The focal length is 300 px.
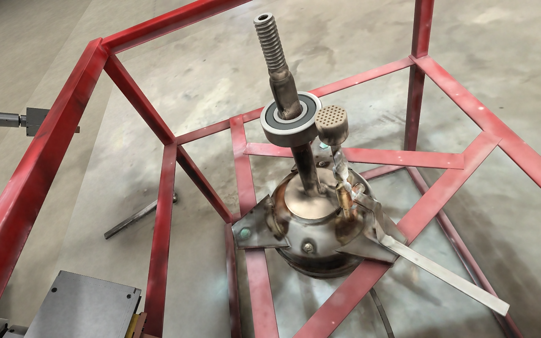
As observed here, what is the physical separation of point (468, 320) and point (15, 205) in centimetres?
75.8

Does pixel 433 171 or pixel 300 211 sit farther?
pixel 433 171

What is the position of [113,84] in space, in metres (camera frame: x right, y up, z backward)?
(-0.943, 0.509, -1.788)

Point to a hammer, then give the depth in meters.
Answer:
(151, 205), 1.030 meters

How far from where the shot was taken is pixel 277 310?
0.716 metres

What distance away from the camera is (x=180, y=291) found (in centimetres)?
82.1

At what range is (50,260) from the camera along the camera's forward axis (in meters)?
1.037

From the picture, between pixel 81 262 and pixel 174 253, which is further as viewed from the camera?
pixel 81 262

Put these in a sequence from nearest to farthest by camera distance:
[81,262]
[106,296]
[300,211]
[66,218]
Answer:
[106,296], [300,211], [81,262], [66,218]

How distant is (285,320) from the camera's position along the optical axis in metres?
0.697

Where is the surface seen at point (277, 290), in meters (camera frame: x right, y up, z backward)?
(0.017, -0.304, -0.746)

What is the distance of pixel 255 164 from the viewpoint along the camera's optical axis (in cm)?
103.6

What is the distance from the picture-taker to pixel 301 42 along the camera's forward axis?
57.35 inches

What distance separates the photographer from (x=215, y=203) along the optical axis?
0.820m

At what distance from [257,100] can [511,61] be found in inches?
35.53

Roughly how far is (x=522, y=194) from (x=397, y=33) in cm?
85.3

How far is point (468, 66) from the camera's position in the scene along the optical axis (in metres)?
1.032

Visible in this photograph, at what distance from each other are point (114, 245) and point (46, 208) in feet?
1.554
